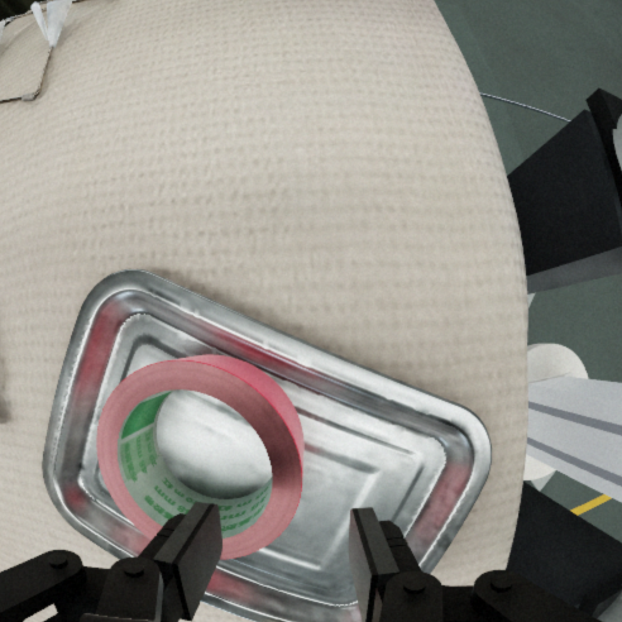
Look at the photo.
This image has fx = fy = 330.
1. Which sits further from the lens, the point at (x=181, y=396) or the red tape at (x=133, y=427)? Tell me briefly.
The point at (x=181, y=396), I'd say.
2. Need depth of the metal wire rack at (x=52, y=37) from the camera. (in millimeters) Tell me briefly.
Estimated at 190 mm.
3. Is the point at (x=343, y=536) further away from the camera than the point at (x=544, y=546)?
No
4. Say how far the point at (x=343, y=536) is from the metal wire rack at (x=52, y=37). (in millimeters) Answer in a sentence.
I'd say 523 mm.
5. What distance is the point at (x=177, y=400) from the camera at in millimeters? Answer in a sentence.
I'd say 178 mm.
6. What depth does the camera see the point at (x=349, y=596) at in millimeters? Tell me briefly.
Estimated at 168 mm.
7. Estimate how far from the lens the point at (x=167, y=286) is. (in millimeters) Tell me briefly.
About 166 mm from the camera.
